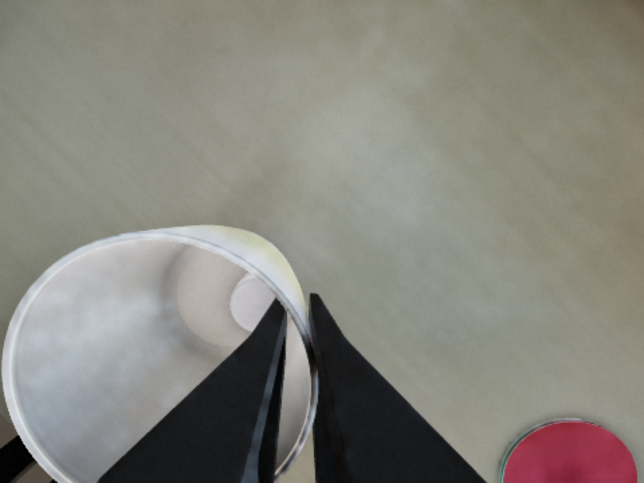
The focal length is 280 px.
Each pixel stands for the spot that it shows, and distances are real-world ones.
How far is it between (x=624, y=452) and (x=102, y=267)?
337 millimetres

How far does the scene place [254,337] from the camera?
7.1 cm

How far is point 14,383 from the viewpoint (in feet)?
0.248

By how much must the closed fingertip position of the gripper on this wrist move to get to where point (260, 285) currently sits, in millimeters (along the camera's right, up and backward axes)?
(-22, 2, -32)

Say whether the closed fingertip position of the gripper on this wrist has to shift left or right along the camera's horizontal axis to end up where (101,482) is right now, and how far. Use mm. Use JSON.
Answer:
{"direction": "left", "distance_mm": 19}

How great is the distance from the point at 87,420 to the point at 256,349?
0.086 meters

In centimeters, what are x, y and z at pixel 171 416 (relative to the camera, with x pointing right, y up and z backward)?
(-2.6, -3.0, -4.5)

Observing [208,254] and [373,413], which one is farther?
[208,254]

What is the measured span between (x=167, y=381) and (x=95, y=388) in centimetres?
3.4

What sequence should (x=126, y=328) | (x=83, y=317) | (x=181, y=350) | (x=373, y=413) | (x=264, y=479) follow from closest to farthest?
(x=373, y=413)
(x=264, y=479)
(x=83, y=317)
(x=126, y=328)
(x=181, y=350)

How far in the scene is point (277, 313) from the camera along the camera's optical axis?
3.39 inches

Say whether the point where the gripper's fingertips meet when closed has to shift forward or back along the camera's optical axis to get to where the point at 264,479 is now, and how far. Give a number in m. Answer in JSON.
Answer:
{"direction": "back", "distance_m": 0.035}

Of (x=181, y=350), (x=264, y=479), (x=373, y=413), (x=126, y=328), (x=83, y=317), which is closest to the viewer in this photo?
(x=373, y=413)

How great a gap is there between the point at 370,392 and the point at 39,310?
10.1 cm

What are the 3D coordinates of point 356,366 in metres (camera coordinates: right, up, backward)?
(0.007, -0.028, -0.062)

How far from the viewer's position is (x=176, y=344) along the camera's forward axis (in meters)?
0.153

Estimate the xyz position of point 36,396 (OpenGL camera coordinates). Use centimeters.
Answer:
(-9.3, -5.1, -8.2)

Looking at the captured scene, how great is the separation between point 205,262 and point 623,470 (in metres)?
0.313

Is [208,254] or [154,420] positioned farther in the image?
[208,254]

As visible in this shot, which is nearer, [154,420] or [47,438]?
[47,438]

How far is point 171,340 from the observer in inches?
5.95

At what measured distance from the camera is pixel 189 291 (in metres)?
0.156

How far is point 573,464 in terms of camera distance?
0.213 m

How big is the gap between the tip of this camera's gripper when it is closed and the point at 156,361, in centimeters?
8.9

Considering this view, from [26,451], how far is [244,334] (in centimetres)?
58.9

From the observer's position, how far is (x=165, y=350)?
0.474 ft

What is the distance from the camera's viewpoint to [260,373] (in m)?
0.057
